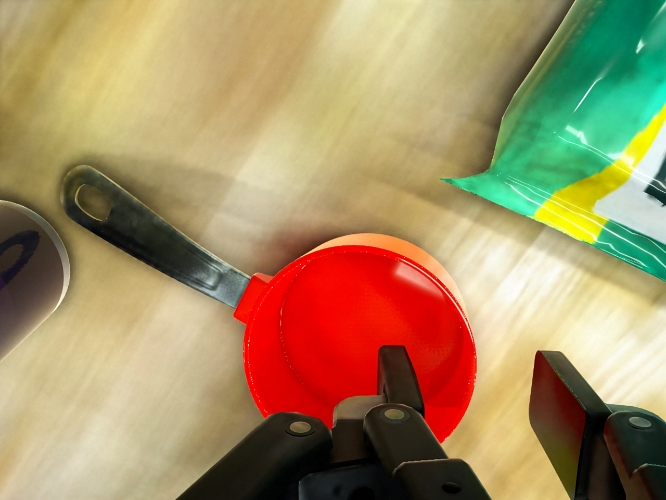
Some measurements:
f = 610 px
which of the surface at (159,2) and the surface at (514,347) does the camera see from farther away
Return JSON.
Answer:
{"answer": "surface at (514,347)"}
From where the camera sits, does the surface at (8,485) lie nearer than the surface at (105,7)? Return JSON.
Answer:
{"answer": false}
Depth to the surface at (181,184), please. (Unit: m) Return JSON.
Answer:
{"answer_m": 0.213}
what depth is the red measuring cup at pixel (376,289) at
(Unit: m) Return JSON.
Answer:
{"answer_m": 0.217}
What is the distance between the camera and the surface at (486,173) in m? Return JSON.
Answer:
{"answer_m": 0.196}
